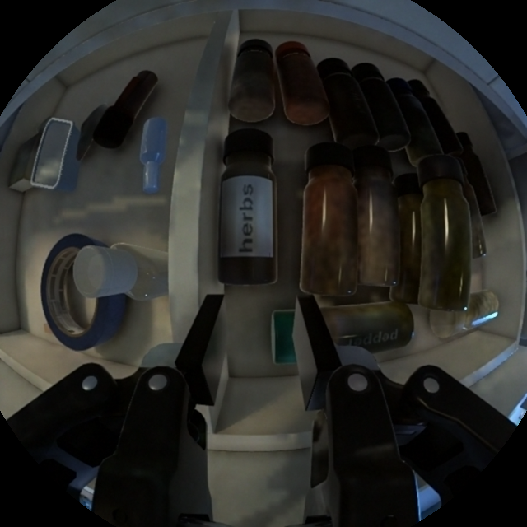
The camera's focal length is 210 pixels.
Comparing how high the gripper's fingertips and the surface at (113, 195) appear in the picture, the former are lower.
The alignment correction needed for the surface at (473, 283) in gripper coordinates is 27.8 centimeters to the right and 4.0 centimeters down.
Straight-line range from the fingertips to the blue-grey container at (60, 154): 27.6 centimeters.
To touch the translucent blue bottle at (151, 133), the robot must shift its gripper 9.9 centimeters to the left, 10.4 centimeters up and 10.5 centimeters forward.
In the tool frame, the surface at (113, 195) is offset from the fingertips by 15.1 centimeters to the left, 5.2 centimeters up and 11.0 centimeters forward.
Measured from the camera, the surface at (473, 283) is 17.4 centimeters away.
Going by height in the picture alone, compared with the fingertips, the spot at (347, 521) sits lower.
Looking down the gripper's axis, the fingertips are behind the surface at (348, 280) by 4.5 centimeters.
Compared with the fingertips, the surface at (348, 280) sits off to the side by 5.6 centimeters to the right.
